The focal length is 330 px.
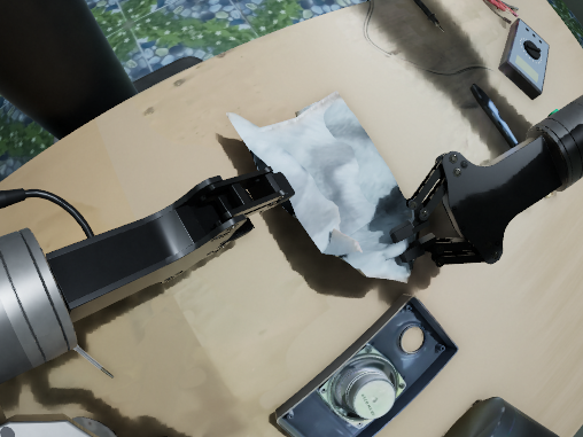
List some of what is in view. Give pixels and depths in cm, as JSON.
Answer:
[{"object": "speaker housing", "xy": [315, 413], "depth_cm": 26.7}, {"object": "round speaker", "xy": [378, 388], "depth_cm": 24.4}]

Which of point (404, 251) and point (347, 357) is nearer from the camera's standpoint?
point (404, 251)

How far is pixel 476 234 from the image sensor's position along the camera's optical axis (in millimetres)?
220

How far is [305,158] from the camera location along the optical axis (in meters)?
0.285

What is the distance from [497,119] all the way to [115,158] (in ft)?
1.373

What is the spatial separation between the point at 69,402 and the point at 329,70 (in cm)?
43.0

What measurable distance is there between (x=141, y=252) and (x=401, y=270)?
185 millimetres

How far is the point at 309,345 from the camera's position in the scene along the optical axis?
0.279 meters

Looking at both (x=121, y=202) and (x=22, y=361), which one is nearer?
(x=22, y=361)

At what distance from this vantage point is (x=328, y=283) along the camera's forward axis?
11.39 inches

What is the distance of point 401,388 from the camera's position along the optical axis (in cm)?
27.2

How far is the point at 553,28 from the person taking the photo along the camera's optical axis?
0.401 m

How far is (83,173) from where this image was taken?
278 mm

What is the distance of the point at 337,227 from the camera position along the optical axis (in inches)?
10.52

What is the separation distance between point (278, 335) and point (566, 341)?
373 mm

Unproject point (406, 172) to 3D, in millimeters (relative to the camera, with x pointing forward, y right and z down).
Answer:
(314, 114, -44)

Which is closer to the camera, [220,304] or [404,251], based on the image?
[404,251]

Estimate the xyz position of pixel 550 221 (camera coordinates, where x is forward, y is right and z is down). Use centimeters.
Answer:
(33.0, 32.2, 0.9)
